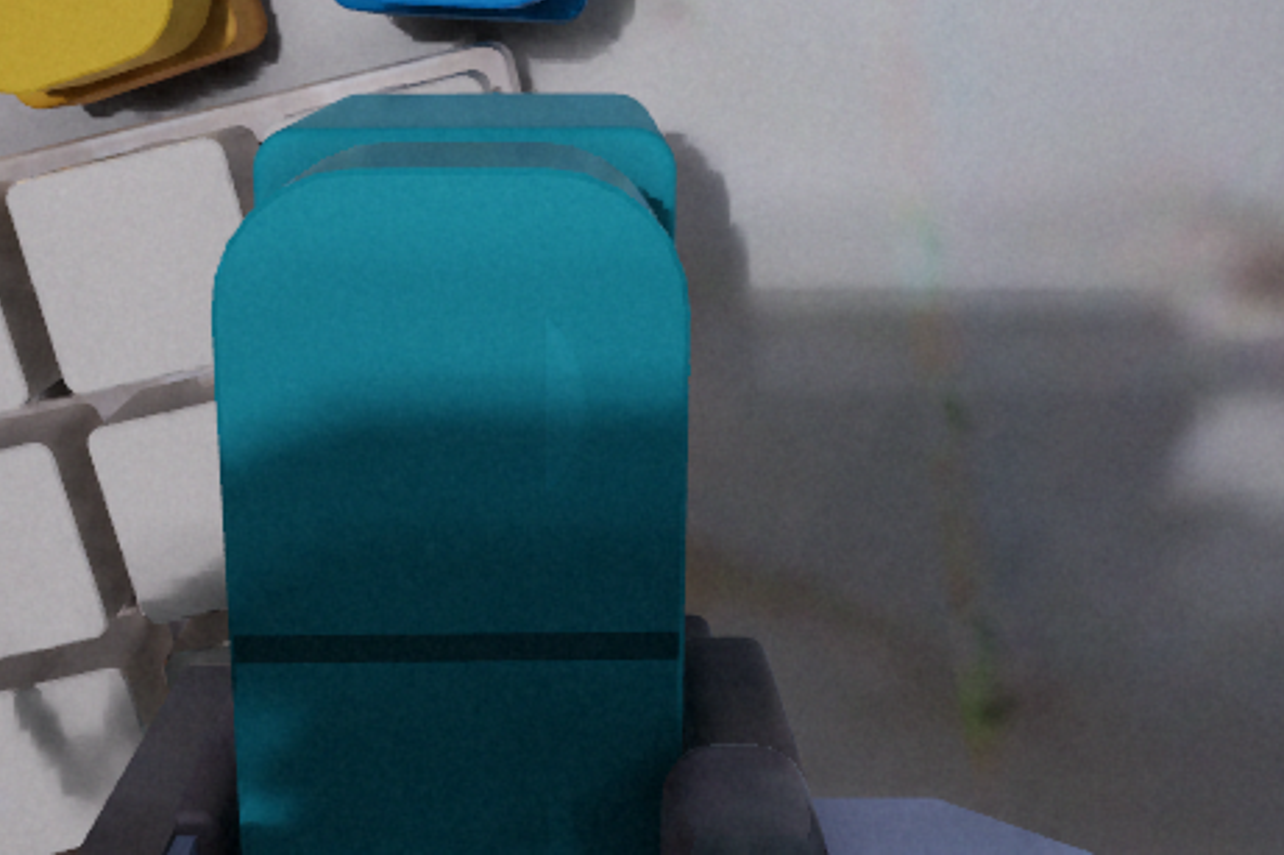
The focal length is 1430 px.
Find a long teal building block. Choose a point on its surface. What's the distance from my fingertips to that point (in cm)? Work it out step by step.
Where the fingertips would meet: pixel (480, 759), depth ≈ 12.5 cm
Long teal building block: pixel (508, 433), depth ≈ 8.8 cm
Forward = object depth - fingertip depth = 8.8 - 12.5 = -3.7 cm
Right of the fingertips ≈ 0.4 cm
Down from the fingertips ≈ -3.0 cm
Total distance = sqrt(forward^2 + right^2 + down^2) = sqrt((-3.7)^2 + 0.4^2 + (-3.0)^2) = 4.8 cm
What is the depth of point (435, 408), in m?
0.09
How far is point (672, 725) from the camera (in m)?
0.09
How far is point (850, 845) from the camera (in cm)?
8.6
